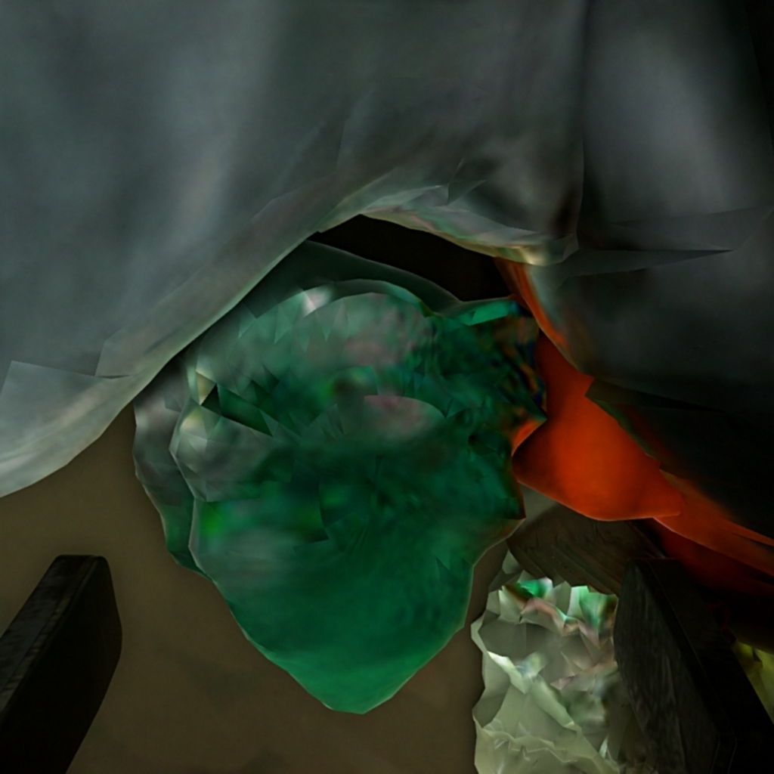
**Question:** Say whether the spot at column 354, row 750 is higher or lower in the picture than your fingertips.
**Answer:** lower

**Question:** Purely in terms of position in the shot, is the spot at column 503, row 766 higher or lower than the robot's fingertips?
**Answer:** lower

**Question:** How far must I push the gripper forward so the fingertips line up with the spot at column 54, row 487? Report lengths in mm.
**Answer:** 6 millimeters

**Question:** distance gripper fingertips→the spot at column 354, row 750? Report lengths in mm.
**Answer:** 68 millimeters

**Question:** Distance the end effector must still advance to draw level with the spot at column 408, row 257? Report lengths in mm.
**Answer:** 42 millimeters

